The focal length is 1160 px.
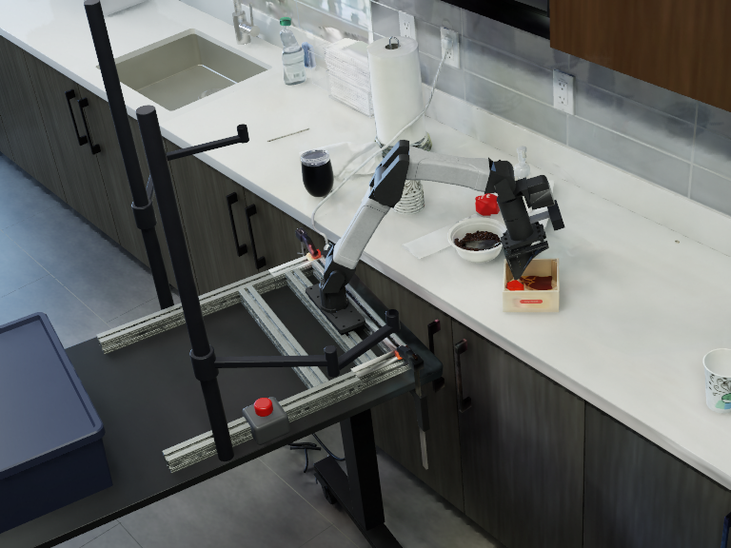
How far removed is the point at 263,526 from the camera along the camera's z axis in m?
3.41

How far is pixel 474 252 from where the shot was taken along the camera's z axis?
285.1 centimetres

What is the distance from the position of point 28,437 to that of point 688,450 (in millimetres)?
1336

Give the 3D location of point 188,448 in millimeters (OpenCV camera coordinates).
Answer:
(-376, 372, 2466)

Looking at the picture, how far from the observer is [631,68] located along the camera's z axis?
233.8 cm

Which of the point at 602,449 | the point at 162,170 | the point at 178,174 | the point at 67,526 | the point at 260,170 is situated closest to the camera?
the point at 162,170

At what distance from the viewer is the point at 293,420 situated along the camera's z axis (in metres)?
2.56

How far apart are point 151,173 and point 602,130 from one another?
1.38 metres

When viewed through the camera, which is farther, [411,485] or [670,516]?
[411,485]

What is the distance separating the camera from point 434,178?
2548 mm

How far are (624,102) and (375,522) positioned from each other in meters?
1.31

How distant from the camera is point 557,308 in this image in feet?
8.89

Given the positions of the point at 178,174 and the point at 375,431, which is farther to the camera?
the point at 178,174

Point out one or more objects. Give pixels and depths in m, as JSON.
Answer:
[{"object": "white paper towel roll", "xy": [392, 74], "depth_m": 3.199}, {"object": "light wooden box", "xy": [544, 268], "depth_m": 2.802}]

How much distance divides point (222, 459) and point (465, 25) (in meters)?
1.46

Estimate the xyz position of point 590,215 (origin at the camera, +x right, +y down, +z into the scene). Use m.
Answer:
(0.589, -0.153, 3.032)

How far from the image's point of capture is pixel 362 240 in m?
2.65

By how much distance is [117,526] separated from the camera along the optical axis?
11.384 feet
